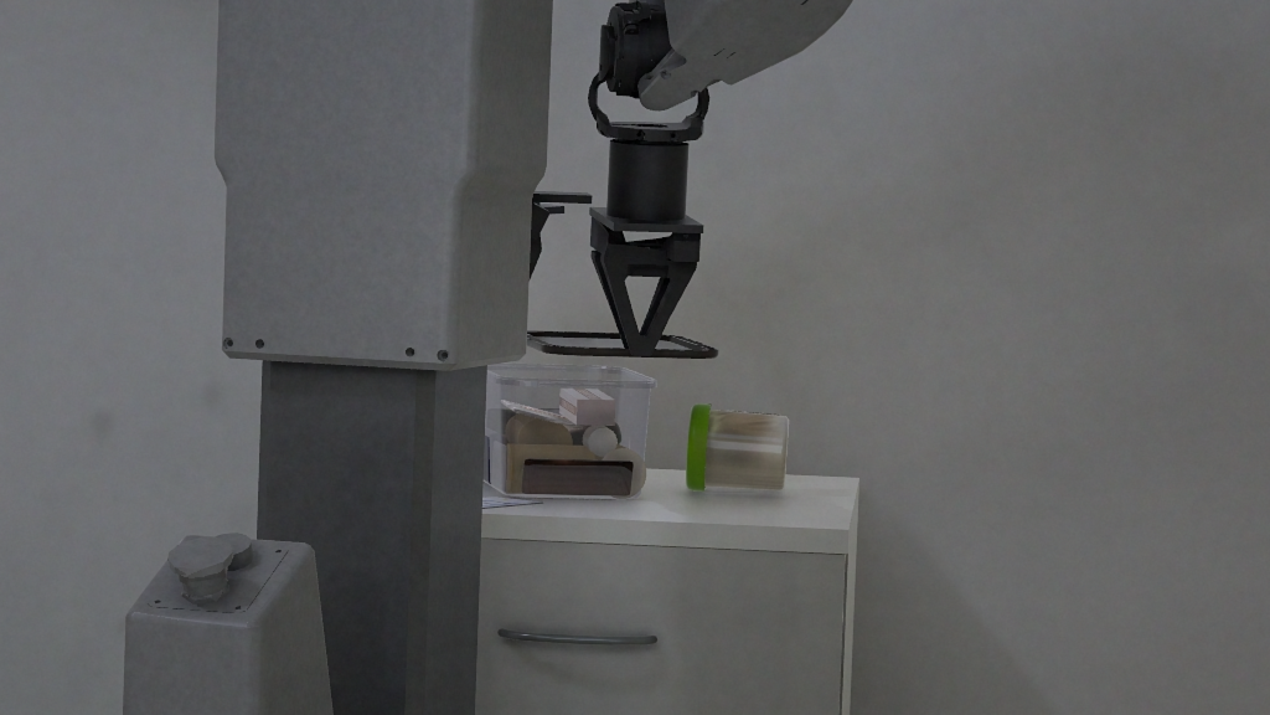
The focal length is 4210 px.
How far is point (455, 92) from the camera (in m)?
2.719
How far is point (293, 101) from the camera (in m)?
2.753
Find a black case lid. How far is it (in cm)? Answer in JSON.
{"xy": [599, 346], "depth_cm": 312.5}
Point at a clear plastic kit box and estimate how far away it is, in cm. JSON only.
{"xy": [540, 422], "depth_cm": 324.4}
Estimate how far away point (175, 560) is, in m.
2.549
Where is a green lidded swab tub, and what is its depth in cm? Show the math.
Position in the image: (754, 458)
Opposite edges: (707, 447), (787, 453)
Size in the image = √((787 - 707)² + (453 - 447)²) = 80 px
Actual size ≈ 6.4 cm
Depth = focal length × actual size / size in the image = 4210 × 6.4 / 80 = 336.8 cm
